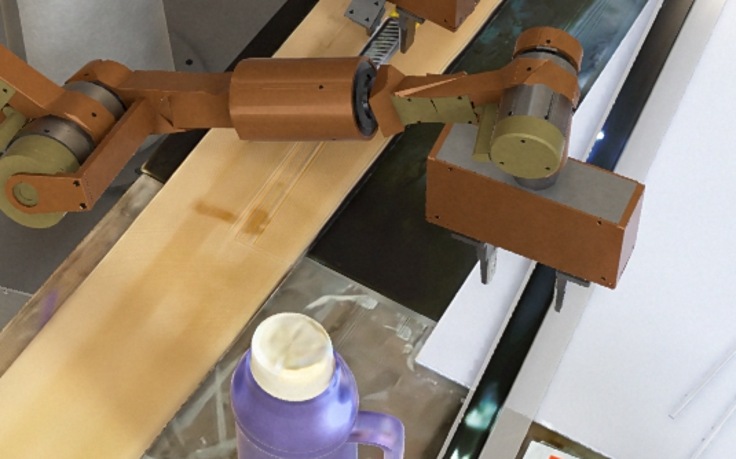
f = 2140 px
How do the purple thermos flask at x=315, y=434 and the long straightedge ruler at x=633, y=136 compare, which is closer to the camera?
=> The purple thermos flask.
How far away from the viewer does pixel x=513, y=73 sit? Answer in m. Roughly is fine.
=> 1.4 meters.
Depth reading at pixel x=48, y=205? Answer in m. Roughly is fine.
=> 1.5 meters.
Is pixel x=18, y=204 nearer to the camera than pixel x=164, y=150, or the other way round?
=> Pixel x=18, y=204.
is the camera less than 1 meter away from pixel x=118, y=70
Write 1 for yes and 0 for no.
=> 0
From this vantage point, how far off is pixel x=259, y=175? Answer in m. Roughly is fine.
=> 1.9 meters.
